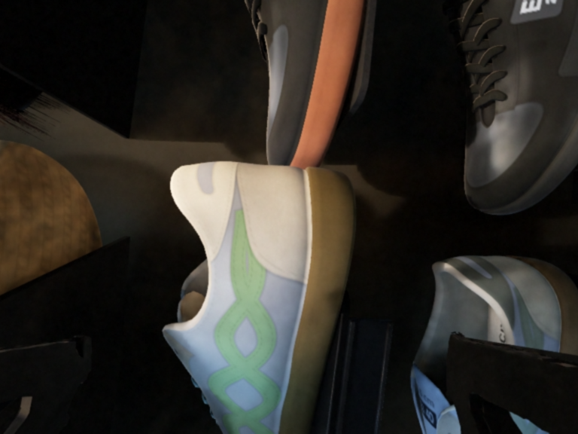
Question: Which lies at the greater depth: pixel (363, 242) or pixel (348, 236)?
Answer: Comparing how far pixel (363, 242) and pixel (348, 236) are from the camera, the farther is pixel (363, 242).

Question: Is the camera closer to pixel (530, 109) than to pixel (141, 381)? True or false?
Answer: True.

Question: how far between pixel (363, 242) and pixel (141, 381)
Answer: Pixel (141, 381) lies at a distance from pixel (363, 242) of about 9.3 inches.

